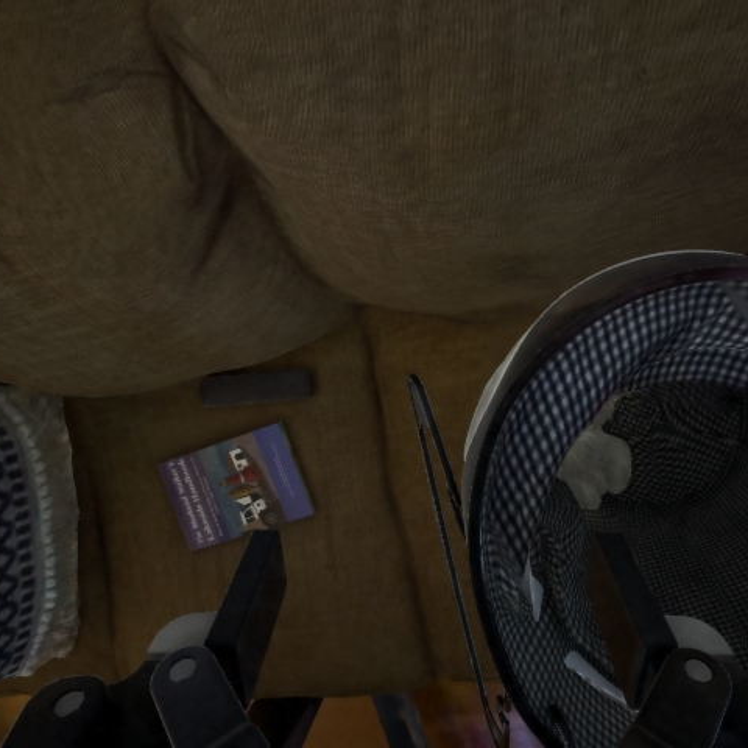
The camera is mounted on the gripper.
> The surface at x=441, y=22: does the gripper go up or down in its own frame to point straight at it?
Up
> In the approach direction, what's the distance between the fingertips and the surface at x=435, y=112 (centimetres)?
About 26.9 cm
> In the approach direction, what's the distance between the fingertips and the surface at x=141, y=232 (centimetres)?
About 32.8 cm
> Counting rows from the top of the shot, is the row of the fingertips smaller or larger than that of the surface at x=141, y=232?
Larger
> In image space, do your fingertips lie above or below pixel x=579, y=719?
Above
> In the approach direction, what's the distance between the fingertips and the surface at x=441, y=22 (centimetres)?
About 26.1 cm
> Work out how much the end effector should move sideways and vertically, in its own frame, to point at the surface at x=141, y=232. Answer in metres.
Left 0.243 m; up 0.034 m
